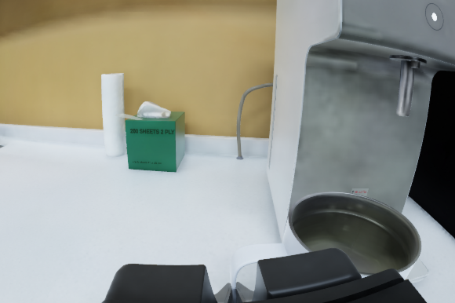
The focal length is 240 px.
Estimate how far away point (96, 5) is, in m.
0.56
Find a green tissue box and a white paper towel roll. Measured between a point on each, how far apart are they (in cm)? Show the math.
Green tissue box: pixel (151, 142), depth ≈ 50.3 cm
White paper towel roll: pixel (113, 101), depth ≈ 54.5 cm
Offset in the image plane ≈ 15.4 cm
Depth offset = 54.5 - 50.3 = 4.2 cm
Distance = √(offset in the image plane² + depth offset²) = √(15.4² + 4.2²) = 16.0 cm
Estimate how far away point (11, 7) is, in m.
0.55
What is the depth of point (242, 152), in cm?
64.1
